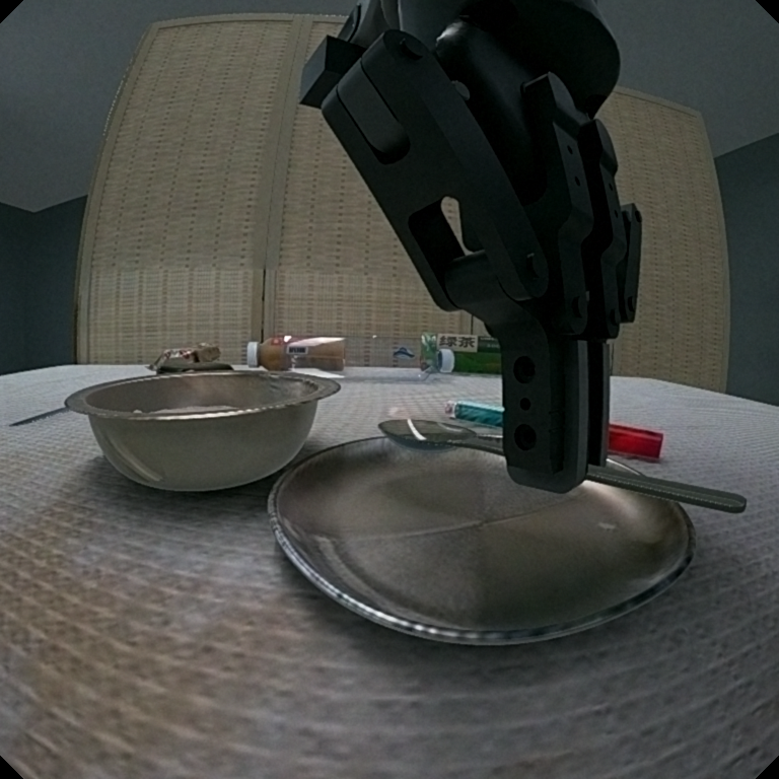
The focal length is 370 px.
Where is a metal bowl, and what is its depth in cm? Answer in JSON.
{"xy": [226, 442], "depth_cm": 11.8}
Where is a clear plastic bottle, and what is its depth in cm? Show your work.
Pixel: (356, 360)
Edge pixels: (280, 357), (442, 359)
Apparent span = sqrt((442 - 280)**2 + (359 - 357)**2) = 162 px
Actual span ~ 21.3 cm
Distance = focal length * actual span / apparent span = 370 * 21.3 / 162 = 48.6 cm
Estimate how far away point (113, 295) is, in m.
0.65
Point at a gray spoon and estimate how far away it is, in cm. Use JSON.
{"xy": [612, 478], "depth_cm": 7.6}
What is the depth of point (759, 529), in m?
0.08
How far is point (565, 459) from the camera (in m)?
0.08
